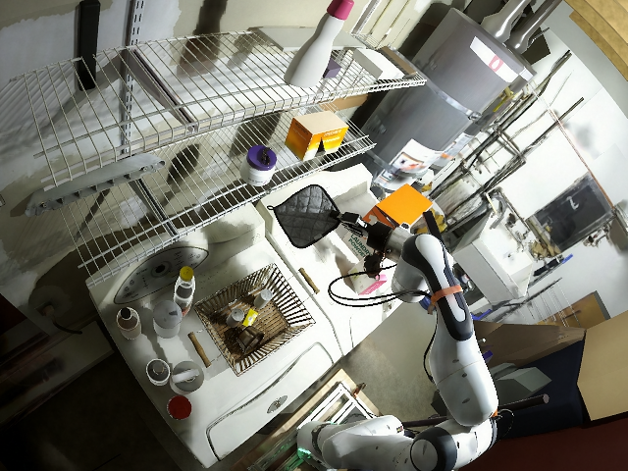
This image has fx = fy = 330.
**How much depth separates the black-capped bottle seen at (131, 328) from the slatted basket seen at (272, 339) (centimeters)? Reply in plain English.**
About 28.8 cm.

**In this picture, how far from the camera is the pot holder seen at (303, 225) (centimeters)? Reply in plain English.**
90.8 cm from the camera.

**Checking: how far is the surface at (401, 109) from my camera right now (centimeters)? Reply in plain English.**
The depth is 149.5 cm.

